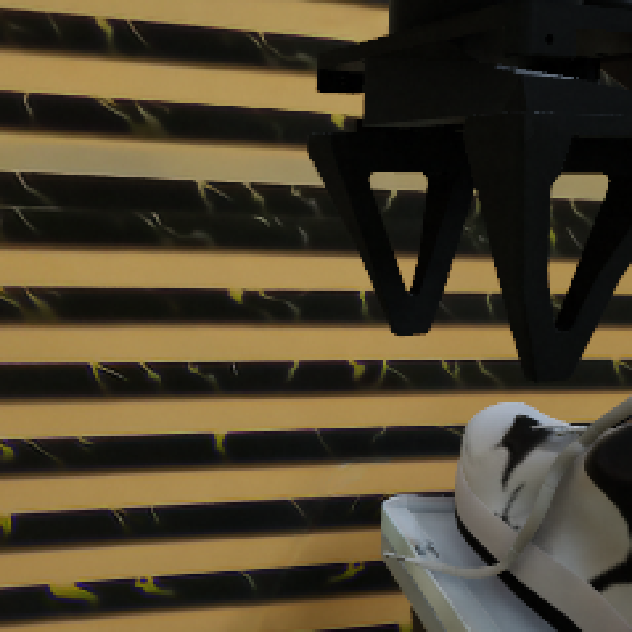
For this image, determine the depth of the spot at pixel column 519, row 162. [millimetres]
About 199 mm from the camera.

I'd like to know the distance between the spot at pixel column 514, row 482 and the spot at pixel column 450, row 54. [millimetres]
Looks like 338 mm.

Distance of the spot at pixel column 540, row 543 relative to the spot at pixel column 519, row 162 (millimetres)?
Roughly 313 mm.

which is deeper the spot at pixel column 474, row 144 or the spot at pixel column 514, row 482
That's the spot at pixel column 514, row 482.

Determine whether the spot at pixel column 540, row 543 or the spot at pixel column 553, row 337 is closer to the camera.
The spot at pixel column 553, row 337 is the nearer one.

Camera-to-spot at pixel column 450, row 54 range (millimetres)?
216 mm from the camera.

